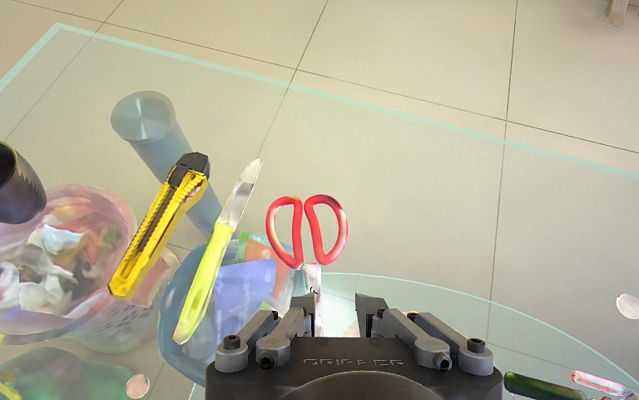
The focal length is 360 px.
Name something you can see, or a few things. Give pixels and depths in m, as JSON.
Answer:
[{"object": "yellow utility knife", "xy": [170, 207], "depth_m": 0.334}, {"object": "red scissors", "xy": [313, 277], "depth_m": 0.318}, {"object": "coin", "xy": [141, 383], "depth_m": 0.281}]

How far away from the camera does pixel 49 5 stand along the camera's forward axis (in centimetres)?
110.2

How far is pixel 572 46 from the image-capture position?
1082 mm

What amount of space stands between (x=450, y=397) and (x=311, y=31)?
1135mm

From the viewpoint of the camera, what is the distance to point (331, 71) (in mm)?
1012

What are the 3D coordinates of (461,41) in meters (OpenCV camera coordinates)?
(0.428, -0.478, 1.079)

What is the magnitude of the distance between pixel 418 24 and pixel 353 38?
0.218m

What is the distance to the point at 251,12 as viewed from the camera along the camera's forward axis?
111.0 centimetres

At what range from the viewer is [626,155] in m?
0.912

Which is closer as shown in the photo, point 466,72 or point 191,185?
point 191,185

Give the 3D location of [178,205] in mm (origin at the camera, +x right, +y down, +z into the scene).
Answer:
(-132, 5, 335)

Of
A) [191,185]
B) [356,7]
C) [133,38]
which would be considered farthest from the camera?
[356,7]

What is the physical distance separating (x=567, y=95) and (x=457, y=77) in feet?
1.005

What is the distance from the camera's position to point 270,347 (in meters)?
0.113

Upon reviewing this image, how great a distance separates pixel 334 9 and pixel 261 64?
1.050 feet

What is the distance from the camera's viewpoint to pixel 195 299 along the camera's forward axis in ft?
0.995

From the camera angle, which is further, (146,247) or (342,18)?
(342,18)

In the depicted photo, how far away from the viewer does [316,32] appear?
1080mm
